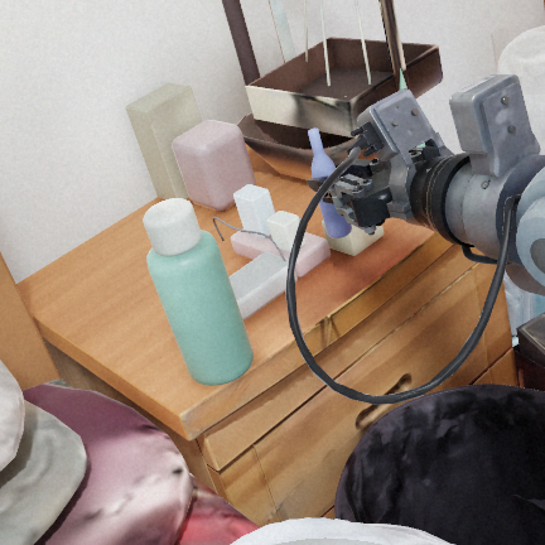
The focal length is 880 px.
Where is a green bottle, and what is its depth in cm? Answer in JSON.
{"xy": [199, 333], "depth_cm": 76.1}
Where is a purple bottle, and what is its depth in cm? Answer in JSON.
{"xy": [319, 158], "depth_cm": 78.6}
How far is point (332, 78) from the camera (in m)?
1.128
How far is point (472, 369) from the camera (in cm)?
103.6
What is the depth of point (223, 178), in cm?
104.9
